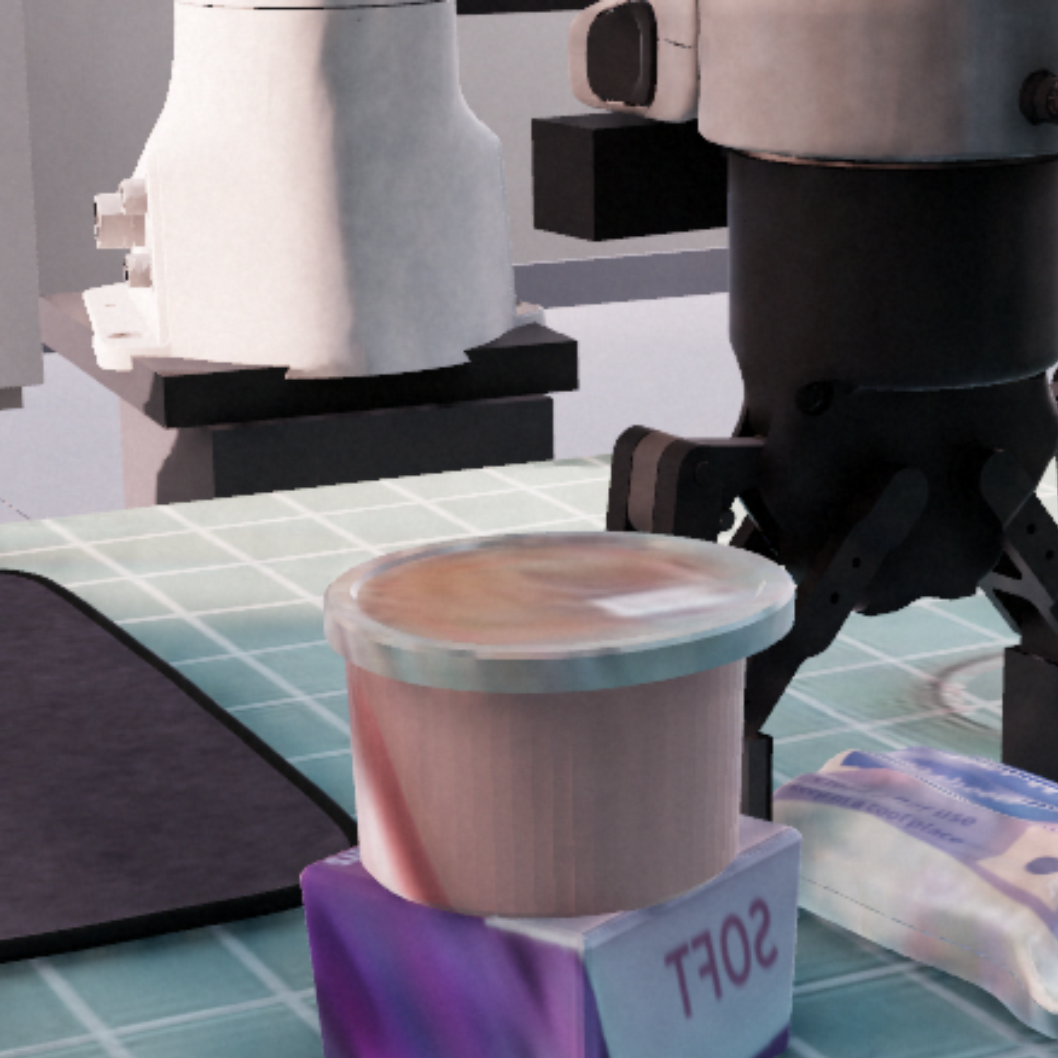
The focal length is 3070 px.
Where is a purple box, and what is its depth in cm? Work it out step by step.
Pixel: (513, 1054)
Edges: (319, 1015), (791, 977)
Apparent size = sqrt((791 - 319)**2 + (1015 - 977)**2) = 474 px
Physical size ~ 9.0 cm
Distance = focal length * physical size / apparent size = 3070 * 9.0 / 474 = 58.3 cm
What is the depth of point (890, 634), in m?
0.886
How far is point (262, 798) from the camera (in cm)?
73.2
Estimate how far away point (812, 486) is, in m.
0.653
